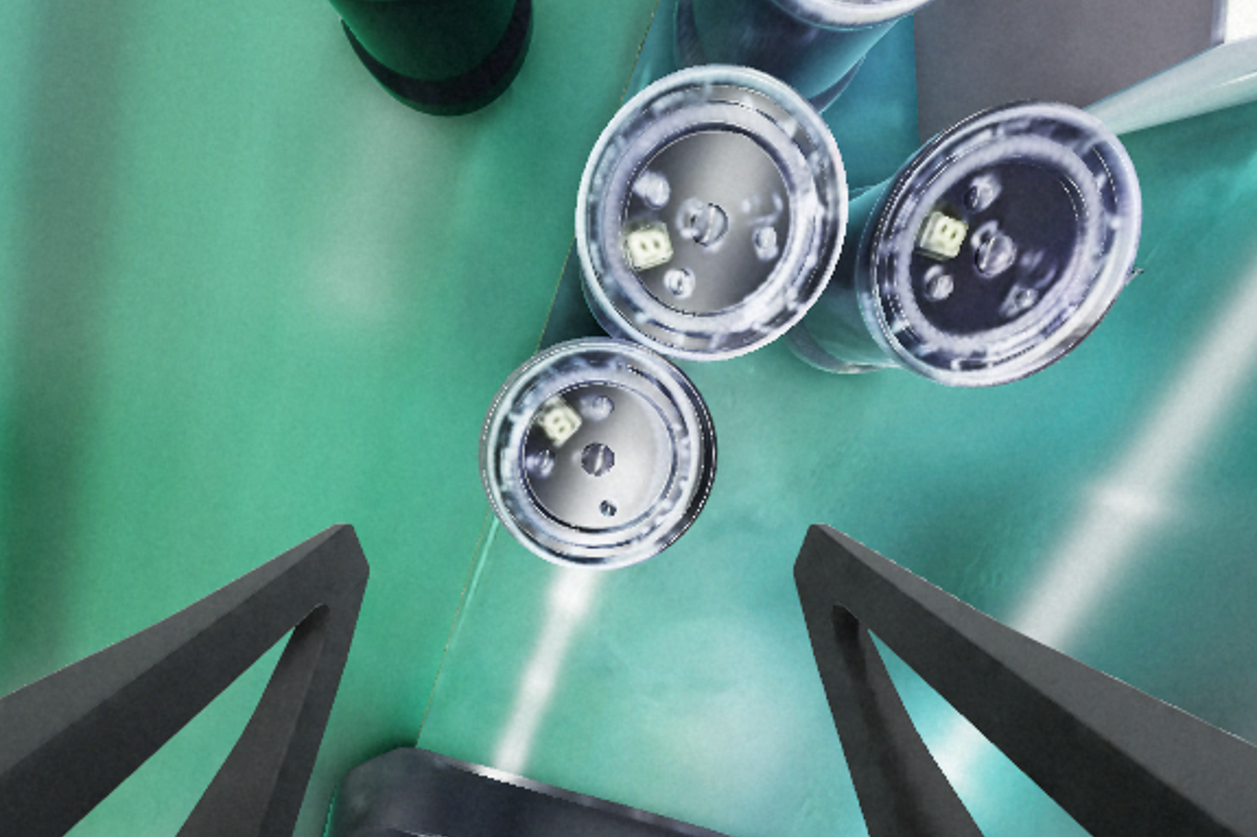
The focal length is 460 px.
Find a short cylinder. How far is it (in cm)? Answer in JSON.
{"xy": [608, 468], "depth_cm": 13.9}
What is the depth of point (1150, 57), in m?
0.11
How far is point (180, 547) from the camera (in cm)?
22.6
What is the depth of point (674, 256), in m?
0.13
